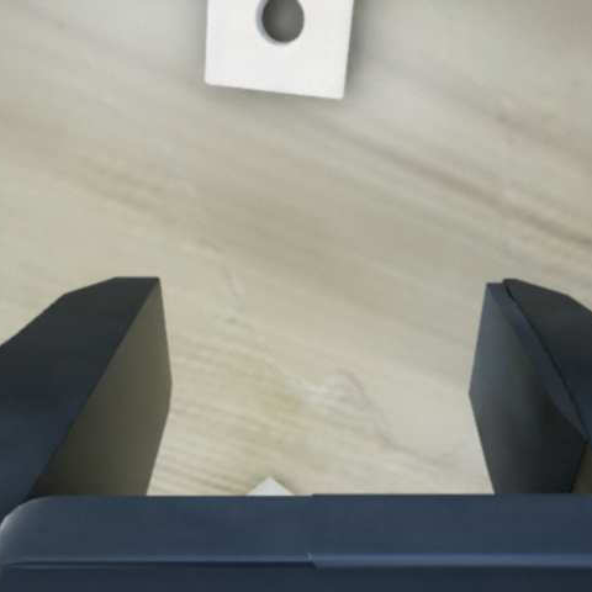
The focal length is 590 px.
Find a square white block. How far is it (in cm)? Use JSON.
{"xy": [228, 45], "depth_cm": 12.5}
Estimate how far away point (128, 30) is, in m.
0.138
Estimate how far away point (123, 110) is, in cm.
14.5
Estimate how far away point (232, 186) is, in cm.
15.4
